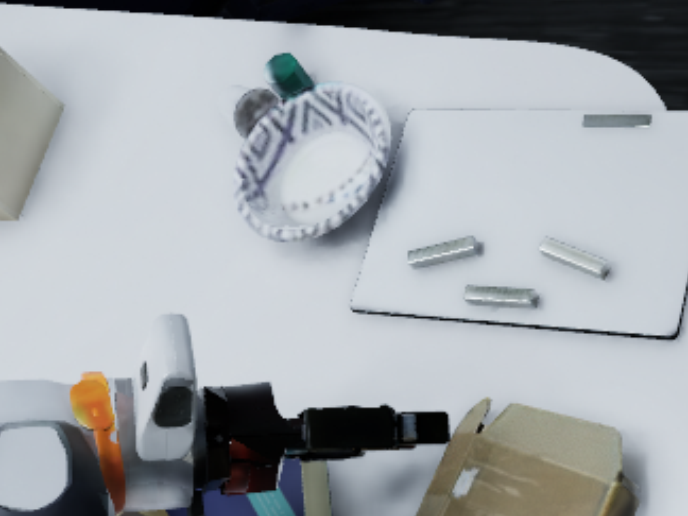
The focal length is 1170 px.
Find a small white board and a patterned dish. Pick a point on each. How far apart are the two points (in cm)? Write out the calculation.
Small white board: at (489, 175), depth ≈ 99.9 cm
Patterned dish: at (302, 170), depth ≈ 107.7 cm
Difference in the image plane ≈ 17.4 cm
Depth difference = 107.7 - 99.9 = 7.8 cm
Distance = √(difference in the image plane² + depth difference²) = √(17.4² + 7.8²) = 19.1 cm
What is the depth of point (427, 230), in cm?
99.8
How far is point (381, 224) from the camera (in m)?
1.017
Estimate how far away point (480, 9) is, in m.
2.117
